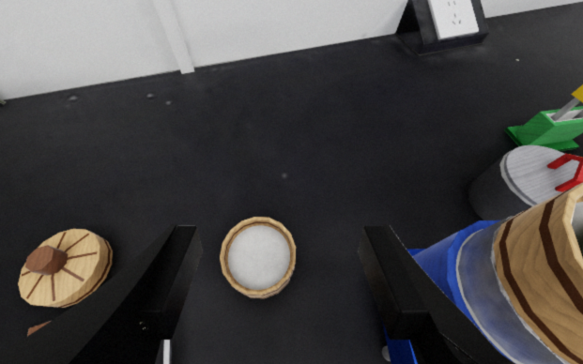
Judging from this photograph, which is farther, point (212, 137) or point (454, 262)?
point (212, 137)

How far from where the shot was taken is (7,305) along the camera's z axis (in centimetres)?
23.5

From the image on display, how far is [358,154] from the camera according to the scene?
1.137 ft

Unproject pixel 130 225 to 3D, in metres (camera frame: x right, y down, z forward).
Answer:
(-0.194, 0.051, 0.281)

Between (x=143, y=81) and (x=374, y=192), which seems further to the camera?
(x=143, y=81)

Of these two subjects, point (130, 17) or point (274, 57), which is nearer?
point (130, 17)

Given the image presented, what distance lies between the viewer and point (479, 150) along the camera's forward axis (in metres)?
0.36

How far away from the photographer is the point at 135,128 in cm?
35.8

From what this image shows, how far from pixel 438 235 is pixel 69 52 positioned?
59.2 cm

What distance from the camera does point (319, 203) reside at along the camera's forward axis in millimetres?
306

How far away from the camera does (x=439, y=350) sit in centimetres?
8.4

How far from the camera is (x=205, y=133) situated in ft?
1.17

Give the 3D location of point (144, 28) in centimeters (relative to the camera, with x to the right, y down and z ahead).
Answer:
(-23.6, -24.7, 36.1)

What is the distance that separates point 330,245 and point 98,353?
0.776ft

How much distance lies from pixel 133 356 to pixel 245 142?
29.5 centimetres

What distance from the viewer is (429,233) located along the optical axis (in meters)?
0.29

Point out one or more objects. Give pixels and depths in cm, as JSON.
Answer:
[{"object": "wooden container", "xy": [259, 247], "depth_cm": 24.7}, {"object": "wooden lid", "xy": [58, 280], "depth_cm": 21.9}]

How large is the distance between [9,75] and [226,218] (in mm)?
435
